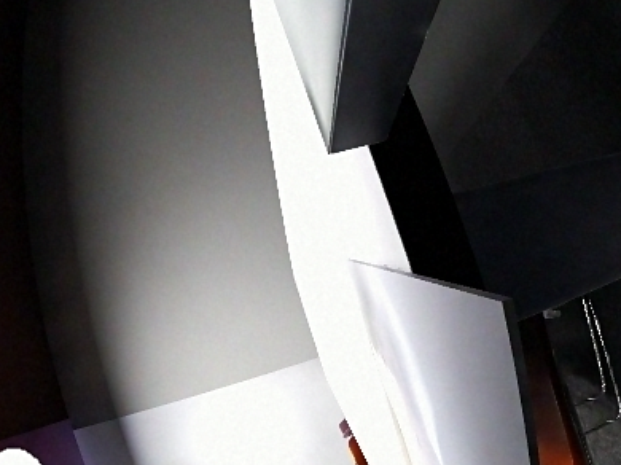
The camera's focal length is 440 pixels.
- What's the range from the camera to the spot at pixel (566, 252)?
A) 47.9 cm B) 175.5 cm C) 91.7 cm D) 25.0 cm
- D
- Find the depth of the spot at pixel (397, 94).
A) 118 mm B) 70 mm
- A
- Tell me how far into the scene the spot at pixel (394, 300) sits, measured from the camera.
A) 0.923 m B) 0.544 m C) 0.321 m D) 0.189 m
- D
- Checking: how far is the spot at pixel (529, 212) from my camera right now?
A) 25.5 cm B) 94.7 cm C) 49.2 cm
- A
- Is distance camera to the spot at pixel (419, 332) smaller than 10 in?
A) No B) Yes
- B
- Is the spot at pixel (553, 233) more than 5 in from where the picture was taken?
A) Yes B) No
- A
